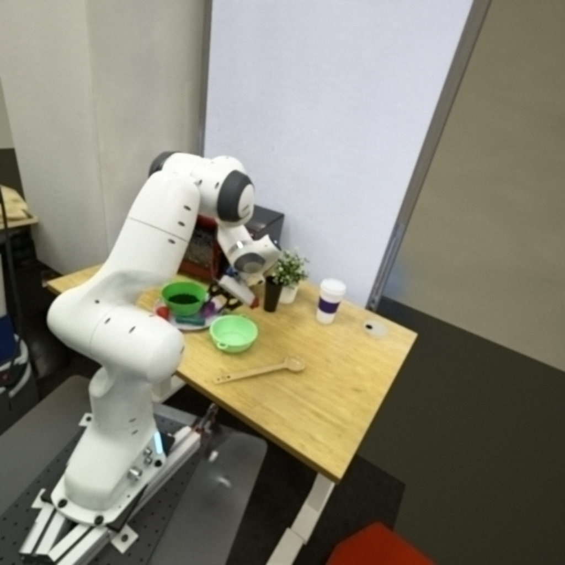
Does the camera see the green bowl at pixel [194, 307] from a shorter distance than the spot at [10, 377]? Write 1 for yes and 0 for no.
1

Say which is nearer to the lens: the green plant at pixel [288, 289] or the beige spoon at pixel [294, 363]. Answer in a sentence.
Looking at the green plant at pixel [288, 289] and the beige spoon at pixel [294, 363], the camera sits closer to the beige spoon.

Estimate depth: the light green container at pixel [222, 329]. No need to be exact. Answer in a sentence.
From where the picture was taken, the light green container at pixel [222, 329] is about 120 cm away.

As seen in the photo, which lies farther from the camera: the spot at [246, 418] or the white cup at pixel [325, 312]? Answer in a sentence.
Checking the spot at [246, 418] against the white cup at pixel [325, 312], the farther from the camera turns out to be the white cup at pixel [325, 312].

What's the camera's distance to the spot at [8, 426]? No need to be exact. Answer in a sentence.
From the lens, the spot at [8, 426] is about 146 cm away.

distance camera the spot at [245, 261]
No need to be exact. Answer in a sentence.
From where the picture was taken, the spot at [245, 261] is about 103 cm away.

Guess how far the spot at [12, 377] is from the lens. No need to be exact. Answer in a sentence.
The range from the camera to the spot at [12, 377] is 141 cm.

